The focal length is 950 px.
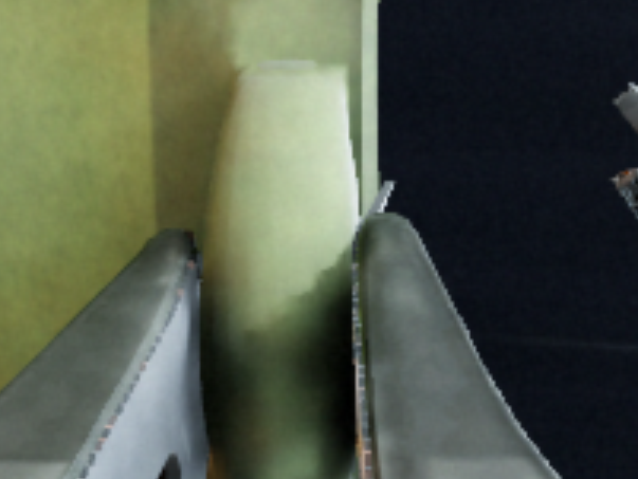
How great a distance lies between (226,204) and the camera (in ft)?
0.250

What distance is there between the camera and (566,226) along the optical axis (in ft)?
4.782

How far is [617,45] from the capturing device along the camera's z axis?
4.489 ft

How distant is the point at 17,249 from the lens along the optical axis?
115 mm

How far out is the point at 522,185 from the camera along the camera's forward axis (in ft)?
4.800

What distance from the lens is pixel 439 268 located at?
1524 mm

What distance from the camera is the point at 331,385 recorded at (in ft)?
0.249
